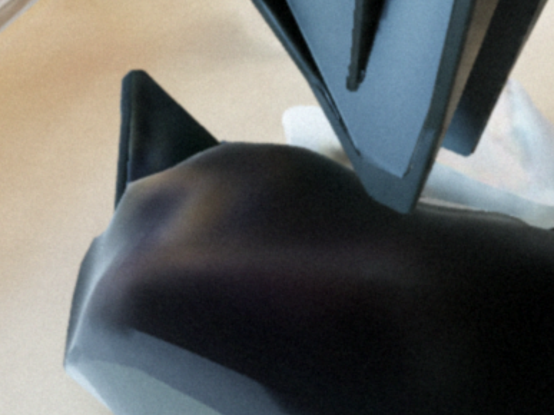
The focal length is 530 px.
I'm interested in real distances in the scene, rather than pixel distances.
<question>how far between pixel <450, 92> and pixel <141, 209></question>
<answer>6.6 in</answer>
<question>how far between pixel <226, 105> and pixel <405, 156></question>
<answer>18.3 in</answer>
<question>how far between pixel <381, 294> and pixel <465, 63></question>
<answer>2.8 in</answer>
<question>If I'm looking through this camera, how far away is pixel <226, 105>?</question>
<answer>22.9 in</answer>
